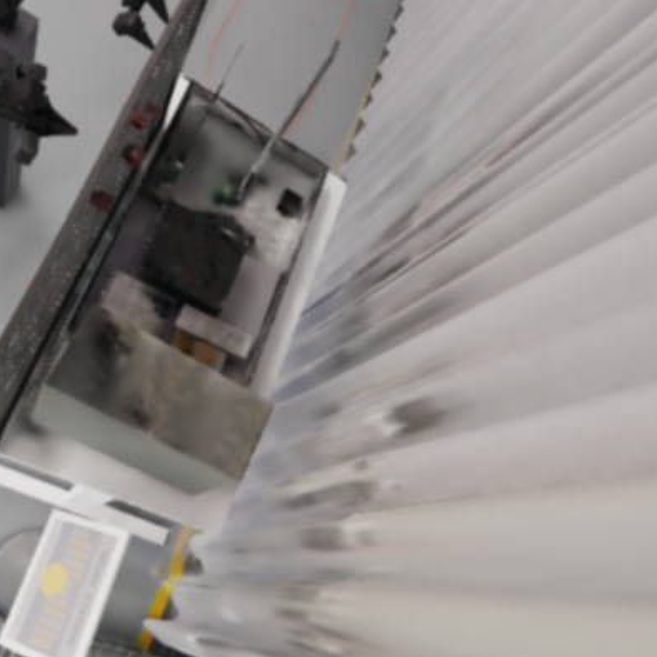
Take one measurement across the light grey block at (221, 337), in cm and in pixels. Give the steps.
Actual size: about 20.4 cm
Edges: (176, 316), (248, 350)
Size in pixels = sqrt((248 - 176)^2 + (350 - 316)^2) = 80 px
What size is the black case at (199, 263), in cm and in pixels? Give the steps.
Actual size: about 23.3 cm
Edges: (148, 238), (233, 280)
Size in pixels = sqrt((233 - 148)^2 + (280 - 238)^2) = 95 px
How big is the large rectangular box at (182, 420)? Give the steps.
Actual size: about 41.6 cm
Edges: (58, 359), (251, 455)
Size in pixels = sqrt((251 - 58)^2 + (455 - 359)^2) = 216 px
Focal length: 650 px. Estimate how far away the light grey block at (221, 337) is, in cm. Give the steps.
Depth = focal length * actual size / size in pixels = 650 * 20.4 / 80 = 165.7 cm
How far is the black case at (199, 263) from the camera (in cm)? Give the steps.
Depth = focal length * actual size / size in pixels = 650 * 23.3 / 95 = 159.4 cm
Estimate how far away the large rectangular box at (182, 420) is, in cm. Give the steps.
Depth = focal length * actual size / size in pixels = 650 * 41.6 / 216 = 125.2 cm
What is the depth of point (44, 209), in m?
2.431
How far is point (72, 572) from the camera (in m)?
1.283
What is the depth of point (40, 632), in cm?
124.8
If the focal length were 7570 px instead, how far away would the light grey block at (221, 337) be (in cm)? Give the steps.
Depth = focal length * actual size / size in pixels = 7570 * 20.4 / 80 = 1930.3 cm
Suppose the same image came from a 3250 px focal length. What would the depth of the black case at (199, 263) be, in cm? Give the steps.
Depth = focal length * actual size / size in pixels = 3250 * 23.3 / 95 = 797.1 cm
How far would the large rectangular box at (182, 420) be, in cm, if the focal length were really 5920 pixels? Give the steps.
Depth = focal length * actual size / size in pixels = 5920 * 41.6 / 216 = 1140.1 cm
